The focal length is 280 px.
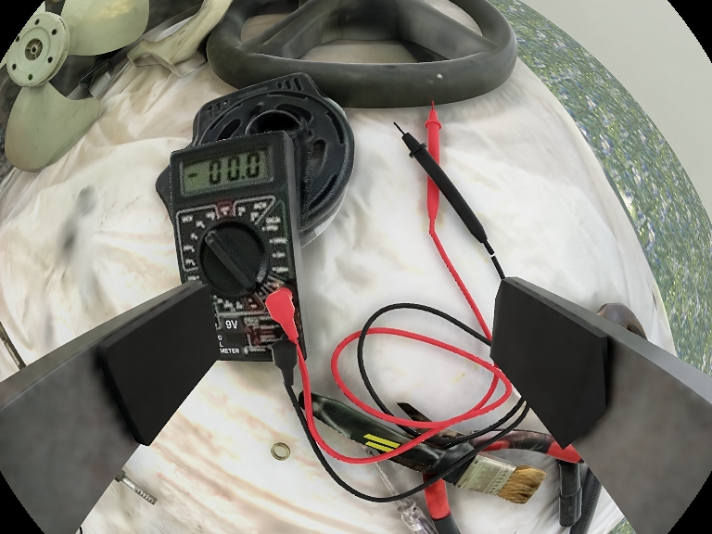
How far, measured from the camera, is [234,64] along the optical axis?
20.2 centimetres

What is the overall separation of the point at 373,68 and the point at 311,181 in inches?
4.84

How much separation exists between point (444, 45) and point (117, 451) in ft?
1.173

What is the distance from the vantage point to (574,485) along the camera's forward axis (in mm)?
122

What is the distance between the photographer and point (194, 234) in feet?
0.430

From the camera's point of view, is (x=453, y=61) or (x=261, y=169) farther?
(x=453, y=61)

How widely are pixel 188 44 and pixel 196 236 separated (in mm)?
268

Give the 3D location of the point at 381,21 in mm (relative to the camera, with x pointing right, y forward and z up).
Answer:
(27, 222, 262)

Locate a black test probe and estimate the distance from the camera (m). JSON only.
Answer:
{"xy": [437, 171], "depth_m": 0.177}

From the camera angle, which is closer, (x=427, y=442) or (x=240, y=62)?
(x=427, y=442)

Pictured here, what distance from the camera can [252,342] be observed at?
144mm

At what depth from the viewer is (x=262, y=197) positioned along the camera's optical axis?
129 millimetres

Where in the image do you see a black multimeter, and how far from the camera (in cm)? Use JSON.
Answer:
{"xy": [265, 292], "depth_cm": 13.8}

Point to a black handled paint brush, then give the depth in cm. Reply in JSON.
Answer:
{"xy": [484, 468], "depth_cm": 12.8}

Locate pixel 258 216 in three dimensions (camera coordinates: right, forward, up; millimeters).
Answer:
(-48, 131, 25)

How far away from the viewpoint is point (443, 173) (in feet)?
0.581

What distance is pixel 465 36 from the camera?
0.207 metres

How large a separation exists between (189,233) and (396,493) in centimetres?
19.6

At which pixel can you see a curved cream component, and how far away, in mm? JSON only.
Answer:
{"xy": [187, 45], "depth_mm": 207}

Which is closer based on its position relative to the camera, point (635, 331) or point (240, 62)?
point (635, 331)

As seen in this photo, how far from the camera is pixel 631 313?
0.152 meters
